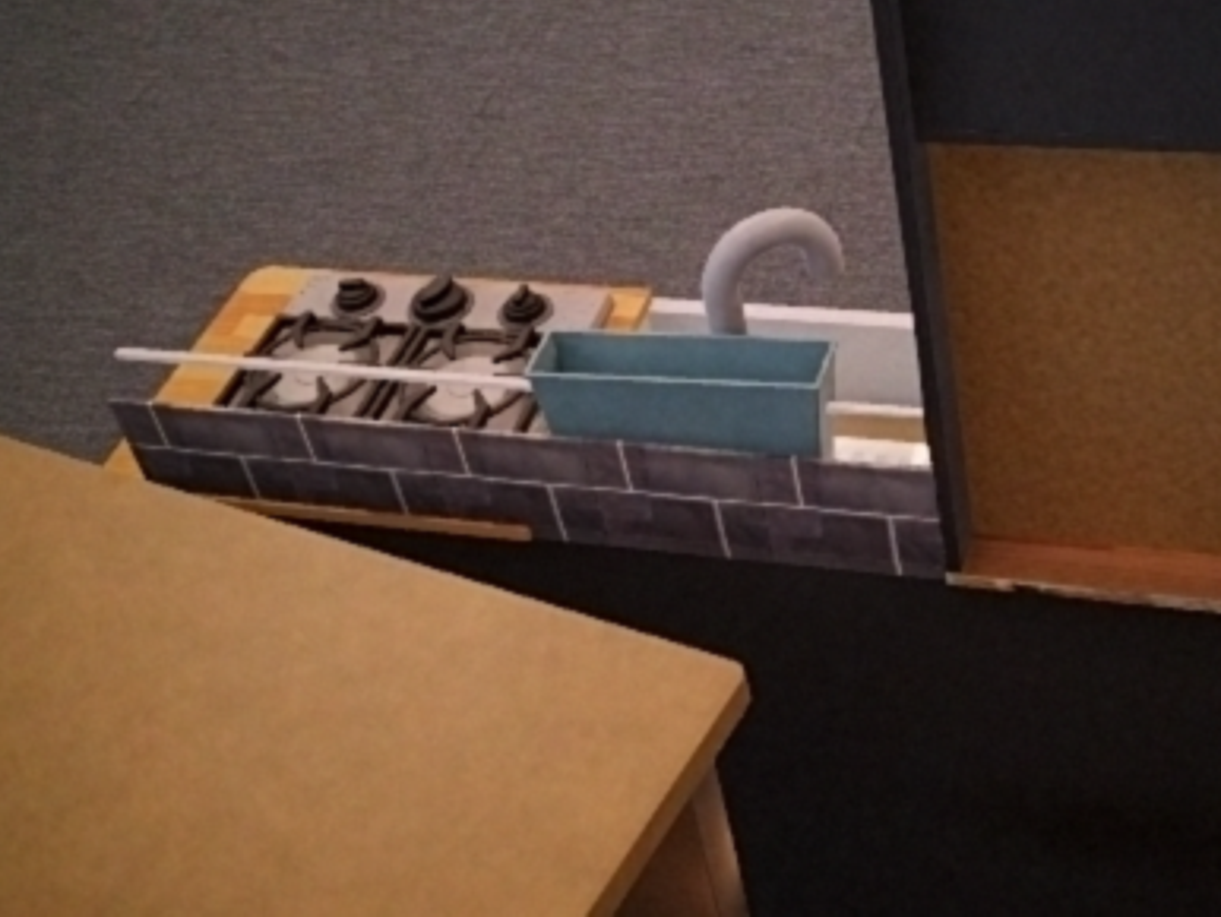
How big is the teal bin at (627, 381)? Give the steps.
Actual span ≈ 21.5 cm
Opposite edges: (528, 380), (834, 399)
Apparent span = √((834 - 528)² + (399 - 380)²) = 307 px
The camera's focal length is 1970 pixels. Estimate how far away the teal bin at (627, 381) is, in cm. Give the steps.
Depth = focal length × actual span / apparent span = 1970 × 21.5 / 307 = 138.0 cm
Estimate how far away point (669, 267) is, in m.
2.581
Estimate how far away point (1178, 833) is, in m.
1.501
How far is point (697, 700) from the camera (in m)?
1.054
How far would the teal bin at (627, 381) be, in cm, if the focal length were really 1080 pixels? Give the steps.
Depth = focal length × actual span / apparent span = 1080 × 21.5 / 307 = 75.6 cm
